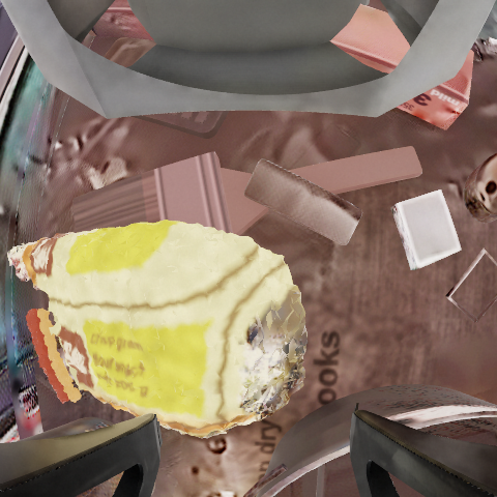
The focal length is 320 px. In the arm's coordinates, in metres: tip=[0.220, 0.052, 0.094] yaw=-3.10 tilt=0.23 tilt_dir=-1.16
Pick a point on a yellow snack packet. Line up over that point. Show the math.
Yellow snack packet: at (167, 308)
Spot straight below the gripper: (269, 378)
Gap right in the picture ≈ -0.049 m
Gap up in the picture ≈ 0.037 m
Picture right, in the arm's axes = (cos(yaw), sin(yaw)) = (cos(-3.10), sin(-3.10)) = (-0.999, -0.042)
Picture up, in the arm's axes = (-sin(yaw), cos(yaw)) = (0.042, -0.999)
Move = gap right × picture right + gap up × picture up = -0.049 × (-0.999, -0.042) + 0.037 × (0.042, -0.999) = (0.051, -0.035) m
Goal = tip + move = (0.220, 0.052) + (0.051, -0.035) = (0.271, 0.017) m
Length of the move = √(0.051² + (-0.035)²) = 0.062 m
Lined up before the move (within 0.02 m)? 0.062 ≥ 0.02, so no
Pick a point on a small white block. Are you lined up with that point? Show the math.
Small white block: at (441, 239)
Spot straight below the gripper: (269, 378)
Gap right in the picture ≈ 0.109 m
Gap up in the picture ≈ 0.076 m
Picture right, in the arm's axes = (cos(yaw), sin(yaw)) = (cos(-3.10), sin(-3.10)) = (-0.999, -0.042)
Picture up, in the arm's axes = (-sin(yaw), cos(yaw)) = (0.042, -0.999)
Move = gap right × picture right + gap up × picture up = 0.109 × (-0.999, -0.042) + 0.076 × (0.042, -0.999) = (-0.106, -0.081) m
Goal = tip + move = (0.220, 0.052) + (-0.106, -0.081) = (0.114, -0.029) m
Length of the move = √((-0.106)² + (-0.081)²) = 0.133 m
Lined up (within 0.02 m)? 0.133 ≥ 0.02, so no
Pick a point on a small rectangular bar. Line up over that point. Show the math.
Small rectangular bar: at (289, 200)
Spot straight below the gripper: (269, 378)
Gap right in the picture ≈ 0.010 m
Gap up in the picture ≈ 0.100 m
Picture right, in the arm's axes = (cos(yaw), sin(yaw)) = (cos(-3.10), sin(-3.10)) = (-0.999, -0.042)
Picture up, in the arm's axes = (-sin(yaw), cos(yaw)) = (0.042, -0.999)
Move = gap right × picture right + gap up × picture up = 0.010 × (-0.999, -0.042) + 0.100 × (0.042, -0.999) = (-0.006, -0.100) m
Goal = tip + move = (0.220, 0.052) + (-0.006, -0.100) = (0.214, -0.048) m
Length of the move = √((-0.006)² + (-0.100)²) = 0.100 m
Lined up before the move (within 0.02 m)? 0.100 ≥ 0.02, so no
